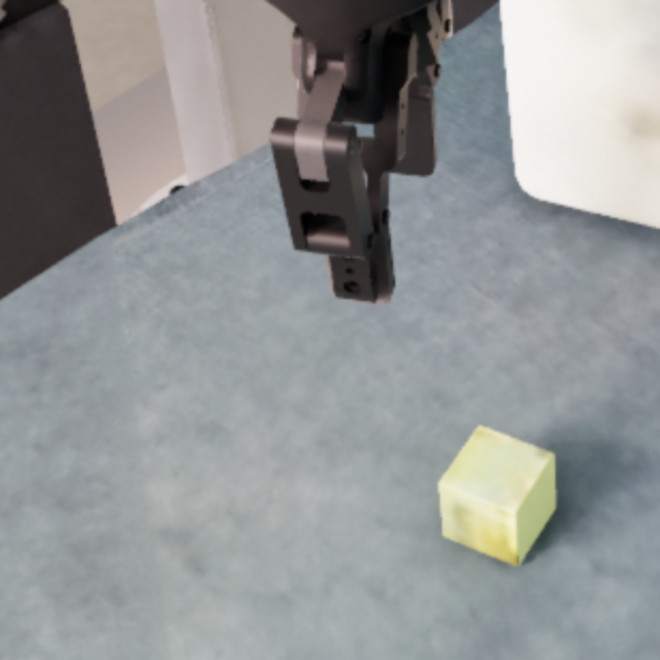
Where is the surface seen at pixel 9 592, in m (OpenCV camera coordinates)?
(-0.129, 0.106, 0.840)

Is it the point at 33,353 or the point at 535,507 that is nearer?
the point at 535,507

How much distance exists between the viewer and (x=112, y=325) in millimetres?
940

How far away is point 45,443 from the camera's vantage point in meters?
0.90

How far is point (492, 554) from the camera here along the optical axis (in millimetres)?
828

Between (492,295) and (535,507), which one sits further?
(492,295)

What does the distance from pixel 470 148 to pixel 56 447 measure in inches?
10.10

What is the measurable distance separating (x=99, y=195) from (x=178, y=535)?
0.40 m

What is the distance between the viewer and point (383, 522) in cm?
84.7

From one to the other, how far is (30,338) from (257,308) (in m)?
0.10

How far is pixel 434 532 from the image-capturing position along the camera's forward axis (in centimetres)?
84.1

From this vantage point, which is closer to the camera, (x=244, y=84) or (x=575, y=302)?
(x=575, y=302)

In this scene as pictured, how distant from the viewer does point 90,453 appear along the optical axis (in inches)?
34.96

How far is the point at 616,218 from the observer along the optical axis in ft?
3.14

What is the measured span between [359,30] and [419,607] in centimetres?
27.3

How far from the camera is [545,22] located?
0.88 meters

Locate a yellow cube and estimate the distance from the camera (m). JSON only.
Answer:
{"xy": [475, 507], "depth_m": 0.812}

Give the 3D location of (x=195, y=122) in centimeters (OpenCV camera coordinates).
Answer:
(-9.2, -14.1, 140.6)
